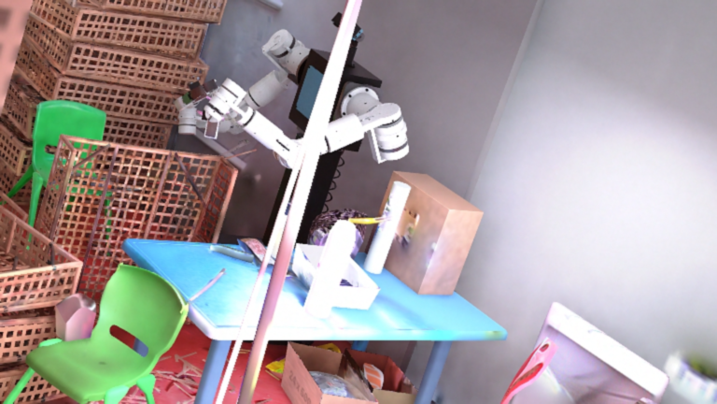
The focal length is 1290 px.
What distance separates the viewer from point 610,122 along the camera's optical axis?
4413mm

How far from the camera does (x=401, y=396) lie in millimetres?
4613

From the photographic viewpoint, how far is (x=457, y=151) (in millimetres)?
4819

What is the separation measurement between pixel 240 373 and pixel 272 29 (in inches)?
64.64

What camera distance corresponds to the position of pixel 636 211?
433.4cm

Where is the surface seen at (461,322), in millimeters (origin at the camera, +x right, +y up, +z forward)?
(353, -410, 4424)

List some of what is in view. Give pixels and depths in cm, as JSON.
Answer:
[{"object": "green chair", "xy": [63, 362], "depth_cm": 372.6}]

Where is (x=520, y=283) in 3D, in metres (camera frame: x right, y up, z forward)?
(0.585, -0.295, 4.667)

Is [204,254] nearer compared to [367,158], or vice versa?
[204,254]

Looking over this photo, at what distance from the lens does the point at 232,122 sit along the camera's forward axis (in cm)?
455.8

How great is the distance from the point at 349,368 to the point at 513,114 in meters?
1.093

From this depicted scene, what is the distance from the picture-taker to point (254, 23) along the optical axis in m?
5.636

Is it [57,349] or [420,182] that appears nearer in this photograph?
[57,349]

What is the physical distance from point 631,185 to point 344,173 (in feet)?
4.332

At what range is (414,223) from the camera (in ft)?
14.994

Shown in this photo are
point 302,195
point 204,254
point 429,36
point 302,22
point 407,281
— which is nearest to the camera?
point 302,195

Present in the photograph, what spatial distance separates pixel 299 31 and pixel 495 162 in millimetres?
1162

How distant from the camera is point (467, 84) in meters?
4.793
